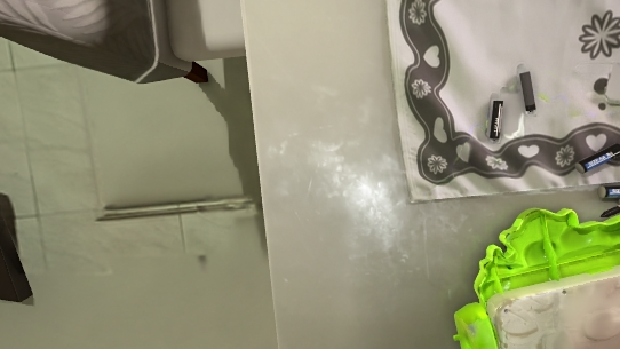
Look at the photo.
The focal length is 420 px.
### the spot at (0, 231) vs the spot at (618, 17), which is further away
spot at (0, 231)

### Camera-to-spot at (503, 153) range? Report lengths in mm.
489

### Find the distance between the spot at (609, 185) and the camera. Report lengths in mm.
488

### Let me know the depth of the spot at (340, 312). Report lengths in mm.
507

